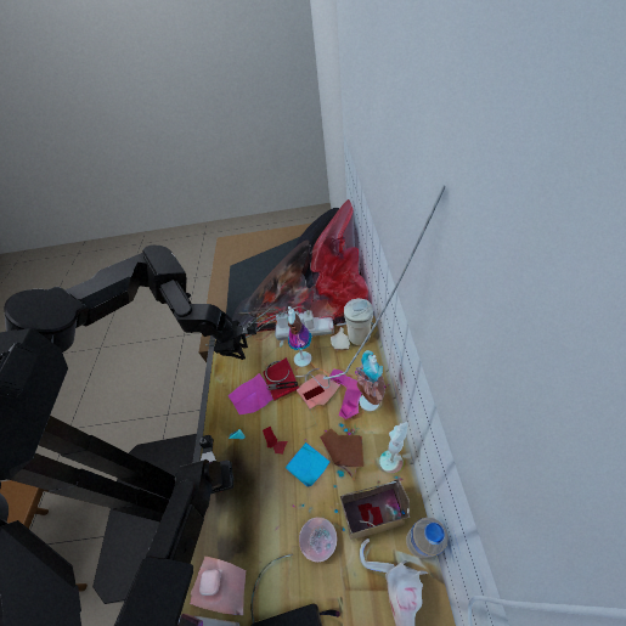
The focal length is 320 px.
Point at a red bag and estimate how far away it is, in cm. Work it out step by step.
Location: (333, 280)
Edges: (310, 264), (358, 255)
Size in pixels = √((358 - 310)² + (264 - 255)²) = 49 px
Physical size ≈ 20.2 cm
Distance = focal length × physical size / size in pixels = 320 × 20.2 / 49 = 131.9 cm
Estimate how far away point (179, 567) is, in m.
0.531
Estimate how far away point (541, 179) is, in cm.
23.7
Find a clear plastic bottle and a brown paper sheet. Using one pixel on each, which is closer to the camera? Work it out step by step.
Clear plastic bottle: pixel (412, 540), depth ≈ 65.3 cm
Brown paper sheet: pixel (347, 457), depth ≈ 90.1 cm
Depths: 65.3 < 90.1
Answer: clear plastic bottle
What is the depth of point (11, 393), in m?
0.516
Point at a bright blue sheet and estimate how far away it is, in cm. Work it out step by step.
Location: (311, 471)
Edges: (296, 478), (318, 452)
Size in pixels = √((318 - 296)² + (478 - 452)²) = 34 px
Physical size ≈ 9.3 cm
Distance = focal length × physical size / size in pixels = 320 × 9.3 / 34 = 87.5 cm
